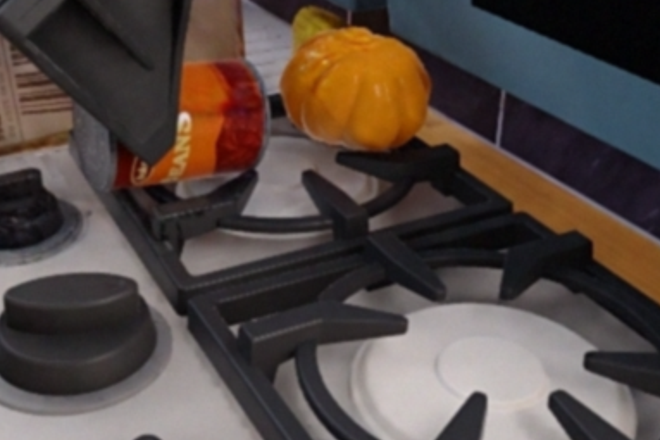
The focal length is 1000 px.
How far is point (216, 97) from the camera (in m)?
0.367
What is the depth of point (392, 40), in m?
0.410
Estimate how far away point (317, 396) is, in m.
0.271
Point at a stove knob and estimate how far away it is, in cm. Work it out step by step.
Position in the image: (73, 333)
Edge pixels: (73, 272), (73, 395)
Size in the image = 395 − 272 = 123 px
Physical size ≈ 3.8 cm
Distance = focal length × physical size / size in the image = 1000 × 3.8 / 123 = 30.9 cm
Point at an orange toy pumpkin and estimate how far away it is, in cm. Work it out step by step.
Position in the image: (342, 80)
Edge pixels: (286, 65), (427, 112)
Size in the image = √((427 − 286)² + (112 − 65)²) = 149 px
Physical size ≈ 6.1 cm
Distance = focal length × physical size / size in the image = 1000 × 6.1 / 149 = 40.9 cm
